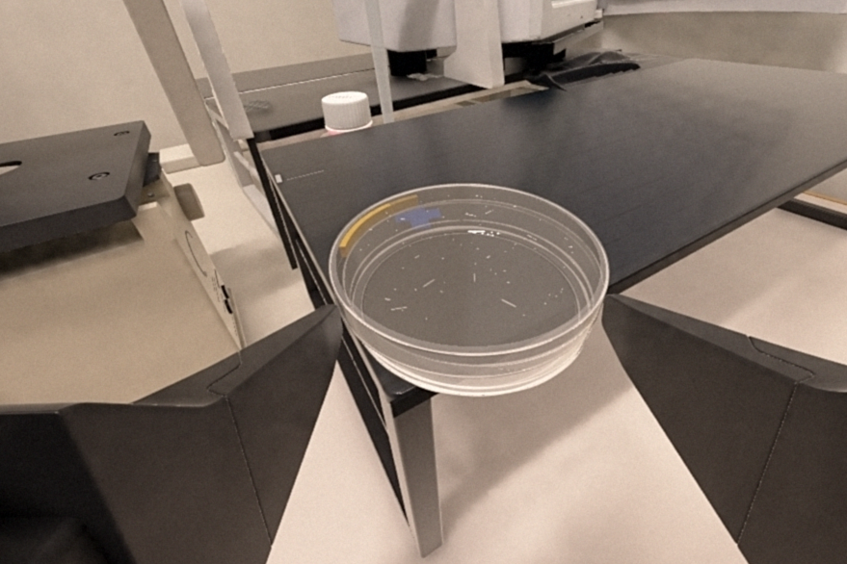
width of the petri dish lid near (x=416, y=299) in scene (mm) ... 84
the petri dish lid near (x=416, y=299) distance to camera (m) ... 0.10
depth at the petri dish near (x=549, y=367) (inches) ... 4
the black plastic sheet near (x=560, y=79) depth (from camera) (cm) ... 38
